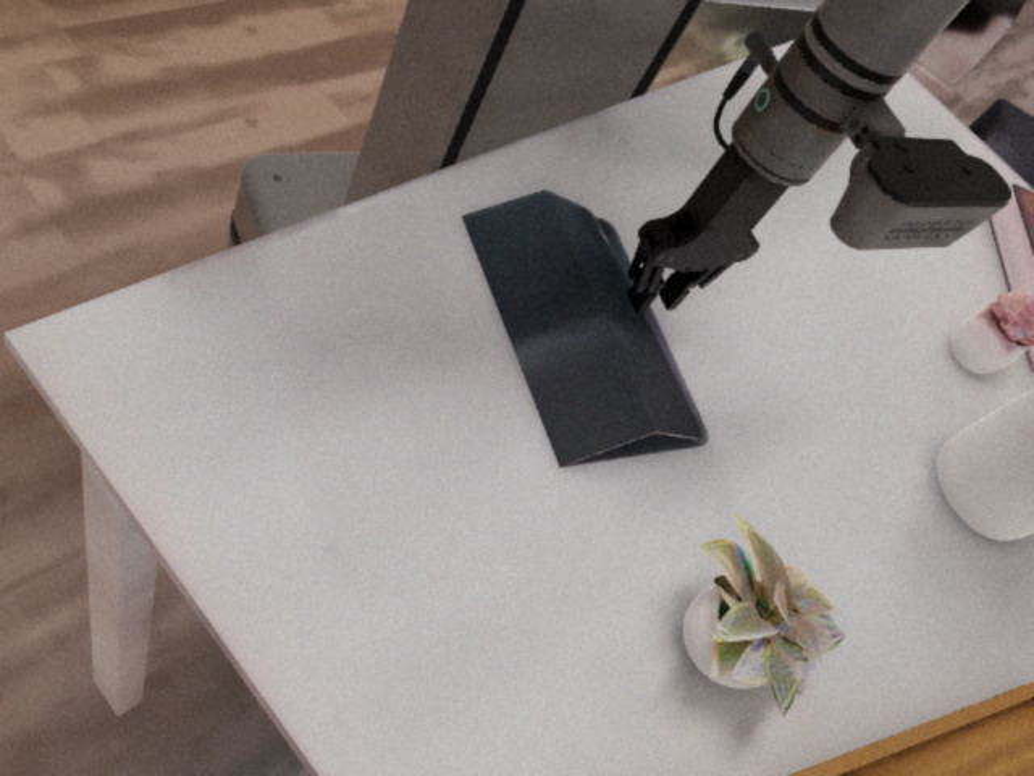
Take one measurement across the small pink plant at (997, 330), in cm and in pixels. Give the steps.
Real size ≈ 5.1 cm
Edges: (982, 308), (1017, 358)
Apparent size = √((1017 − 982)² + (358 − 308)²) = 61 px
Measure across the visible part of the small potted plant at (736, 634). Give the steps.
Real size ≈ 8.5 cm
Edges: (704, 672), (797, 567)
Apparent size = √((797 − 704)² + (672 − 567)²) = 140 px
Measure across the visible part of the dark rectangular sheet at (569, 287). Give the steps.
Real size ≈ 21.2 cm
Edges: (533, 193), (636, 455)
Apparent size = √((636 − 533)² + (455 − 193)²) = 282 px
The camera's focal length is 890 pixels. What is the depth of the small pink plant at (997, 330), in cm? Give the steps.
Distance from the camera = focal length × real size ÷ apparent size = 890 × 5.1 ÷ 61 = 74.4 cm
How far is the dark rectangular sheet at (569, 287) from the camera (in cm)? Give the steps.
Distance from the camera = focal length × real size ÷ apparent size = 890 × 21.2 ÷ 282 = 66.9 cm
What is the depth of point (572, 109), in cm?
92.8
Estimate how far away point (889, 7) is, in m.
0.424
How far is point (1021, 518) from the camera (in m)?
0.653
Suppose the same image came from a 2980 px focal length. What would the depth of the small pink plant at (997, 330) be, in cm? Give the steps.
Distance from the camera = focal length × real size ÷ apparent size = 2980 × 5.1 ÷ 61 = 249.1 cm
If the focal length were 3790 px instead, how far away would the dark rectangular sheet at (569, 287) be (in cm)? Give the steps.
Distance from the camera = focal length × real size ÷ apparent size = 3790 × 21.2 ÷ 282 = 284.9 cm
